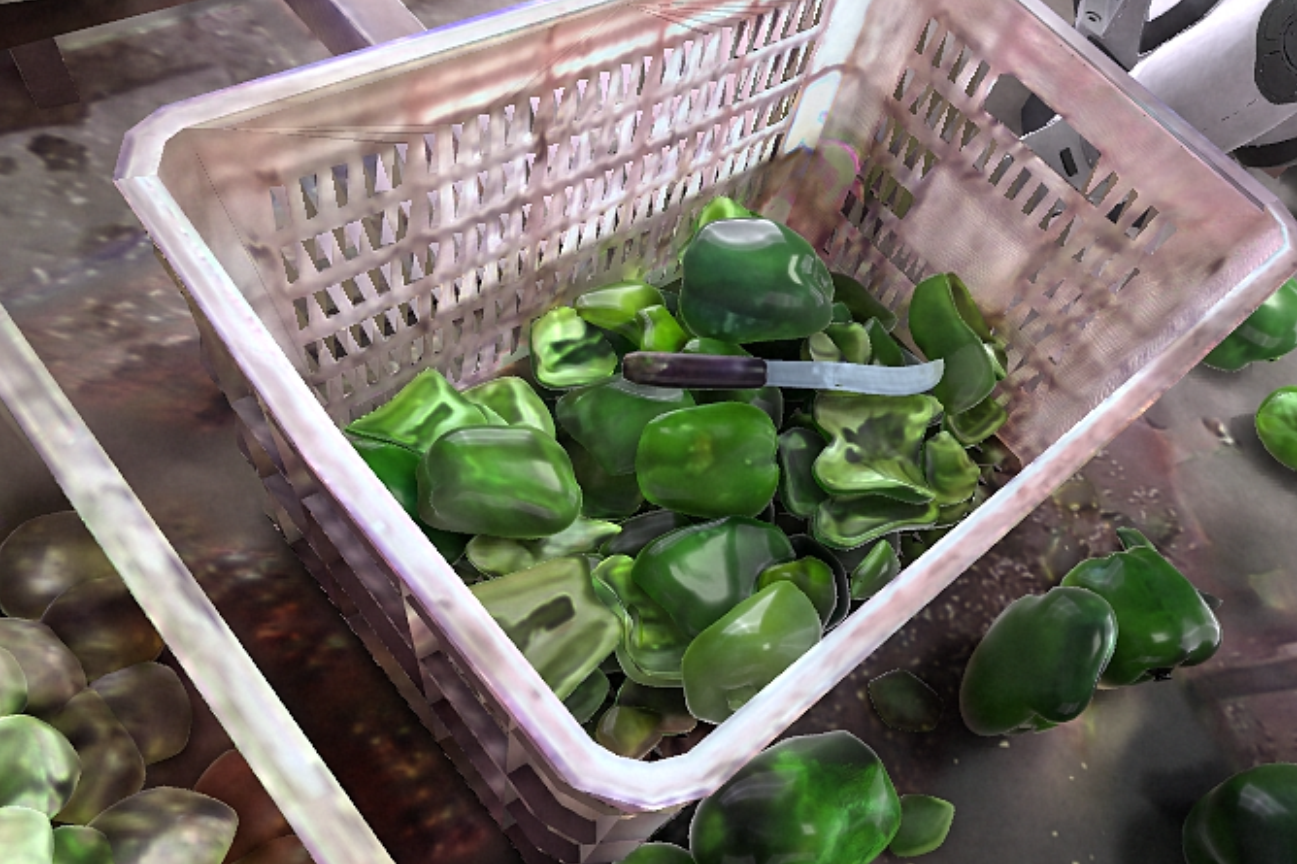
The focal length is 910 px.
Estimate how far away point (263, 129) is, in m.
0.398
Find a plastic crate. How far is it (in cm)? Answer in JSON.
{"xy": [59, 463], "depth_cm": 31.3}
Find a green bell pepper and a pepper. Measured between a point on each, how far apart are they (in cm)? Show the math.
Green bell pepper: pixel (831, 785), depth ≈ 49.6 cm
Pepper: pixel (1039, 653), depth ≈ 56.7 cm
Gap across the image ≈ 15.3 cm
Depth gap = 56.7 − 49.6 = 7.1 cm
Distance = √(gap across the image² + depth gap²) = √(15.3² + 7.1²) = 16.9 cm
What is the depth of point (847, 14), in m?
0.644
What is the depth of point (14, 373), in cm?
32.5
